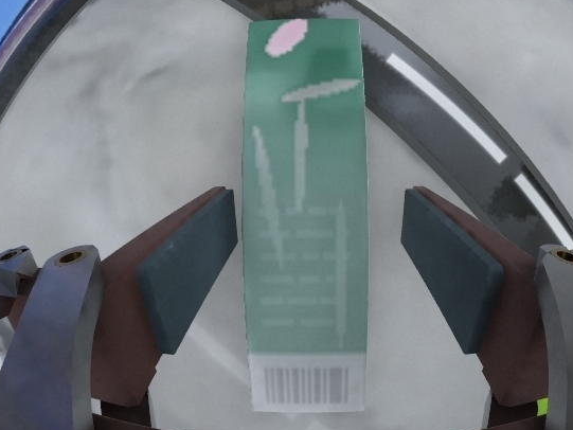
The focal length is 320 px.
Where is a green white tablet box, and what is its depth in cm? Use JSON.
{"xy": [310, 202], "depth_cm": 9.1}
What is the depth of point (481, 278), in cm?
5.1
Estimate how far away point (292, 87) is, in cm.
8.9
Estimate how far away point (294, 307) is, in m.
0.09
